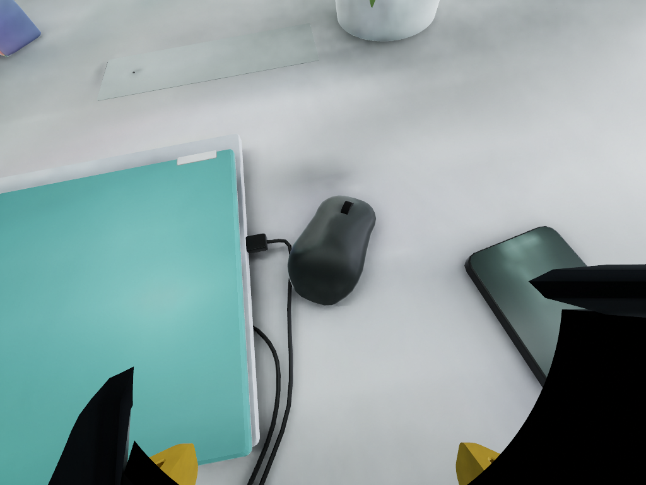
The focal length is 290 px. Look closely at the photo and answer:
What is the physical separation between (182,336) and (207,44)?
407mm

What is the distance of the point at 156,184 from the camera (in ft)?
0.86

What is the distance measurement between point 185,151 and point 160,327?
172mm

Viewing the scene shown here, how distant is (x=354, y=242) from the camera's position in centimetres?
22.0

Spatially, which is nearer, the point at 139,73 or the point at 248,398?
the point at 248,398

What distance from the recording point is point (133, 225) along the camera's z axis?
24.6cm

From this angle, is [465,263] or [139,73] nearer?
[465,263]

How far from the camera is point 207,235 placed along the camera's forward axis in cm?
23.6

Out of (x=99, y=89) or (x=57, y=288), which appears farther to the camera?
(x=99, y=89)

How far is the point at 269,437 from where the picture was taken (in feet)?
0.63

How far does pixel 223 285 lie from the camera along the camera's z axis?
217mm

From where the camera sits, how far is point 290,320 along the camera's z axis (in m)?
0.22

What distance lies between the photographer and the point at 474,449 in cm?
8.7

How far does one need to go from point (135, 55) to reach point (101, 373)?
430 millimetres

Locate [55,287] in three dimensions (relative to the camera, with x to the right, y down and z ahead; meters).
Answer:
(-0.209, 0.035, 0.227)

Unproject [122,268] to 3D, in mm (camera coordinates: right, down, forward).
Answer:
(-158, 20, 229)

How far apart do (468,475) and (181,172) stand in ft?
0.93
